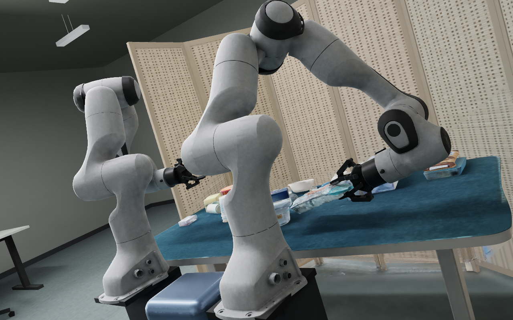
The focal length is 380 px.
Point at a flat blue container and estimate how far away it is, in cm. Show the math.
Position in the image: (446, 173)
Edges: (427, 179), (466, 163)
Apparent span = √((466 − 427)² + (179 − 163)²) = 42 px
Physical span ≈ 15.4 cm
Distance from the camera = focal length × physical span ÷ apparent span = 380 × 15.4 ÷ 42 = 139.3 cm
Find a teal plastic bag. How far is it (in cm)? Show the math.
Position in the image: (330, 195)
Edges: (290, 208), (349, 184)
Apparent span = √((349 − 290)² + (208 − 184)²) = 64 px
Physical span ≈ 19.0 cm
Distance from the camera = focal length × physical span ÷ apparent span = 380 × 19.0 ÷ 64 = 112.8 cm
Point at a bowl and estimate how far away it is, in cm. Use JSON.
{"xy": [295, 186], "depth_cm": 170.3}
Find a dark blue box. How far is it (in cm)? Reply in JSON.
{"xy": [280, 194], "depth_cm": 136.4}
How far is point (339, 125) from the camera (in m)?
2.283
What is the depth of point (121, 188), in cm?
111.3
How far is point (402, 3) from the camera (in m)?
1.912
